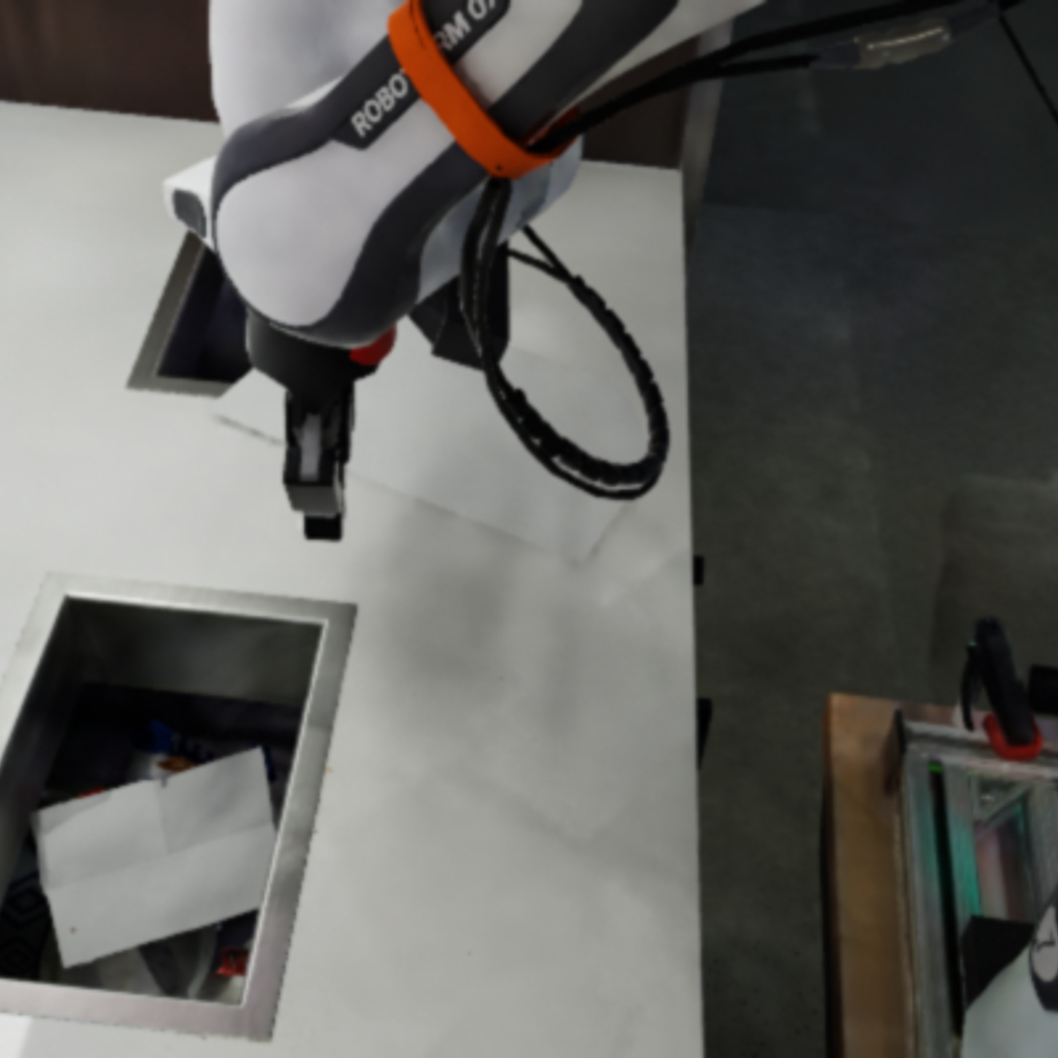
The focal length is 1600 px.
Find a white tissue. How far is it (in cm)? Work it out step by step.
Position in the image: (99, 903)
Endpoints: (142, 780), (182, 930)
Size in the image = √((182 - 142)² + (930 - 780)²) = 155 px
Actual size ≈ 9.0 cm
Depth = focal length × actual size / size in the image = 1600 × 9.0 / 155 = 92.9 cm
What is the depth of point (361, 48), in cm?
69.2
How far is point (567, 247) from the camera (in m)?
1.263
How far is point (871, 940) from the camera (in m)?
0.929
